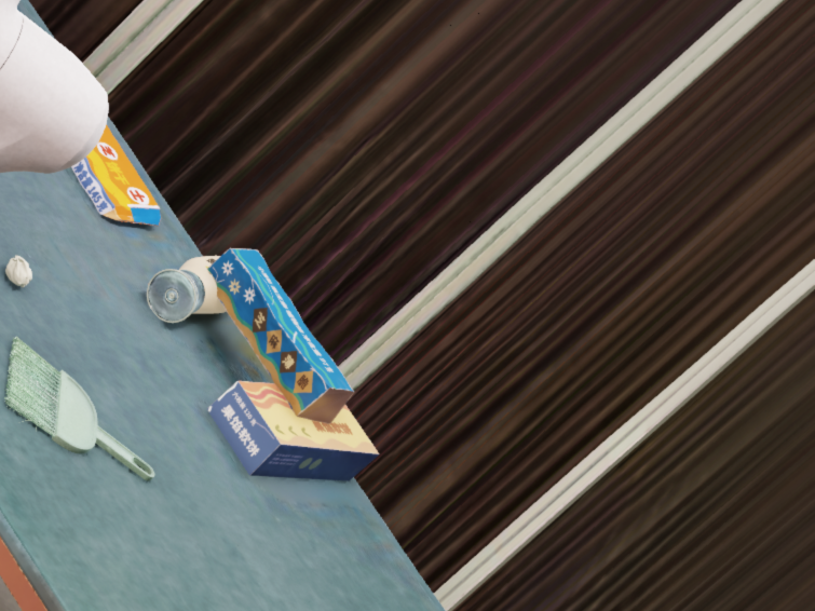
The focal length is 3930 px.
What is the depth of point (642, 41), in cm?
469.6
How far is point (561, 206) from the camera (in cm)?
476.8
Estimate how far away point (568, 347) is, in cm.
460.7
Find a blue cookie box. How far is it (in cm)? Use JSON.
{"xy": [273, 329], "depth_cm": 421.0}
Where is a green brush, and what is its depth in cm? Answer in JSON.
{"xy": [39, 395], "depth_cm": 389.2}
